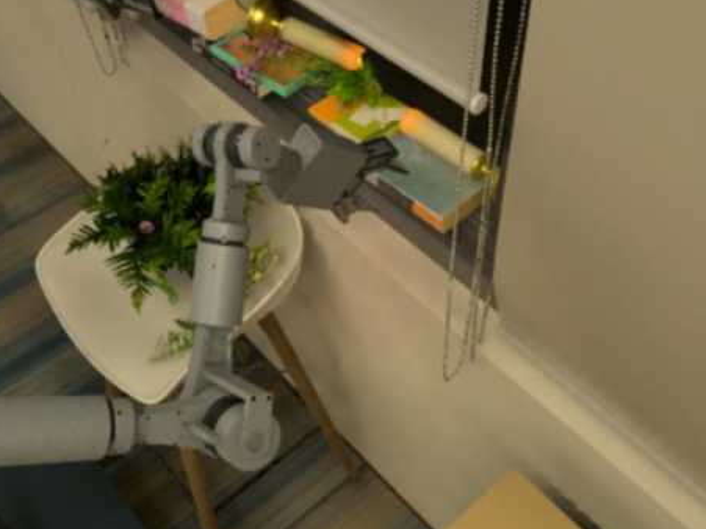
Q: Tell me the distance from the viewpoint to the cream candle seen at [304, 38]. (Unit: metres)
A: 1.29 m
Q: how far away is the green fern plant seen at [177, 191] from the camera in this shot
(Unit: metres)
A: 1.23 m
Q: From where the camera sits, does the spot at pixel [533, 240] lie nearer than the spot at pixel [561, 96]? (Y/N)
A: N
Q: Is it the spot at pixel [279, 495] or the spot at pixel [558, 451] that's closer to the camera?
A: The spot at pixel [558, 451]
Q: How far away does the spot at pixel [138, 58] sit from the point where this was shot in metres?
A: 1.61 m
